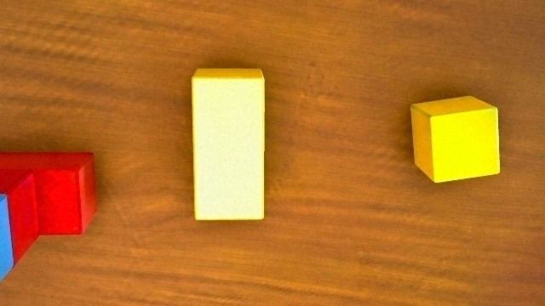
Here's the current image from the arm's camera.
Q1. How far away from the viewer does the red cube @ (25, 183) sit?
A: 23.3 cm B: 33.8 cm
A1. A

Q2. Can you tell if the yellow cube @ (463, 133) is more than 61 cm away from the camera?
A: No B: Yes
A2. A

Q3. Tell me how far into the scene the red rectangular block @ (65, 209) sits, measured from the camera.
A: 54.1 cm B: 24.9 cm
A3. B

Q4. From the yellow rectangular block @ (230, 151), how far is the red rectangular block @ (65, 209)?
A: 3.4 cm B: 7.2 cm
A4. B

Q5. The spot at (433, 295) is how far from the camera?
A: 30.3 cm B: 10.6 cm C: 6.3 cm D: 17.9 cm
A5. A

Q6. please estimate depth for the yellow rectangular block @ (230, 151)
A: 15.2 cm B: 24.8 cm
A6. B

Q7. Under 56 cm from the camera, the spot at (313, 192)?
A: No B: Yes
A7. B

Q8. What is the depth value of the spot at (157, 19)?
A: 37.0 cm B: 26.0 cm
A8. B

